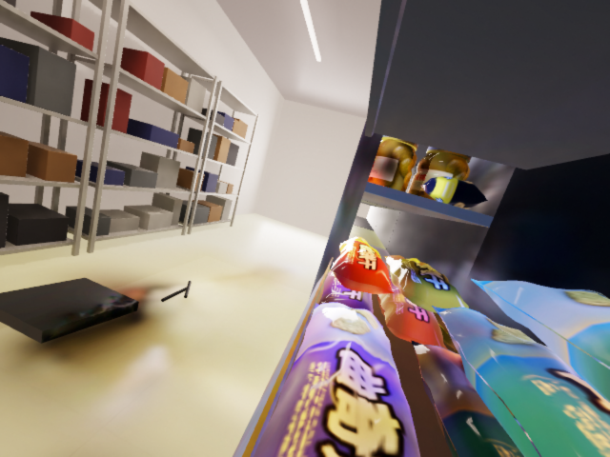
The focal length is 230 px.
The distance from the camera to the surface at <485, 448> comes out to 130 mm.
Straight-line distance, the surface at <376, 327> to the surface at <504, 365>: 82 mm.
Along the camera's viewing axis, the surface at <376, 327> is 194 mm out.
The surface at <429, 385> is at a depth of 187 mm.
